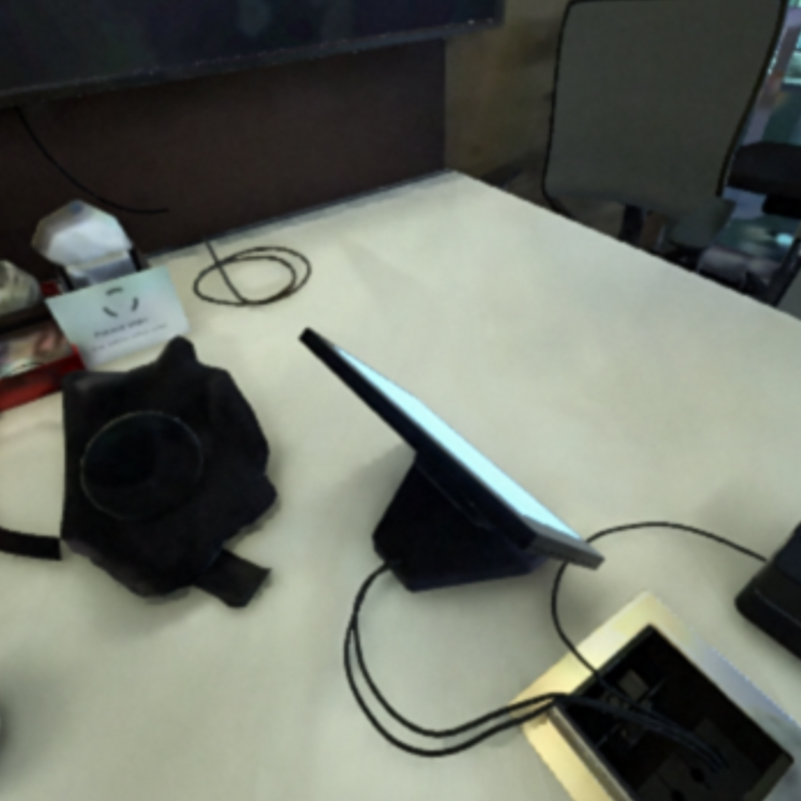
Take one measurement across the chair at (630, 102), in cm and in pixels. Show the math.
Actual span ≈ 47.0 cm
Edge pixels: (554, 83), (743, 132)
Apparent span = sqrt((743 - 554)^2 + (132 - 83)^2) = 195 px
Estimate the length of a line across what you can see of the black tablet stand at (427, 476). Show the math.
Actual span ≈ 12.7 cm
Edge pixels: (372, 542), (461, 436)
Apparent span = sqrt((461 - 372)^2 + (542 - 436)^2) = 138 px
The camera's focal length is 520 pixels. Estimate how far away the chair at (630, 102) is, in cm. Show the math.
Distance = focal length * actual span / apparent span = 520 * 47.0 / 195 = 125.3 cm
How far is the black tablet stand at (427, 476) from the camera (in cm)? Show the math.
Distance = focal length * actual span / apparent span = 520 * 12.7 / 138 = 47.9 cm
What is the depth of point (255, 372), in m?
0.70
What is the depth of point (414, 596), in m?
0.45
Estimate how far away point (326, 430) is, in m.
0.61
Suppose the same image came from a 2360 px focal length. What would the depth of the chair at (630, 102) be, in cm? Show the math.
Distance = focal length * actual span / apparent span = 2360 * 47.0 / 195 = 568.8 cm
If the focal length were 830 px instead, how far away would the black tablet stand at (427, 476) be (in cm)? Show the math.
Distance = focal length * actual span / apparent span = 830 * 12.7 / 138 = 76.4 cm
